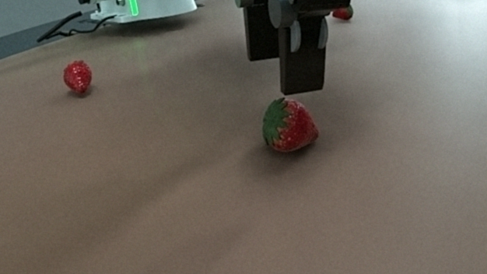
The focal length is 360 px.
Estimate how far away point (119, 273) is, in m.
0.145
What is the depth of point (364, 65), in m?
0.357
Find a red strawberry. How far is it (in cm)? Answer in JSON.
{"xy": [284, 124], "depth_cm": 20.9}
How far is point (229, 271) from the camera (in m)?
0.141
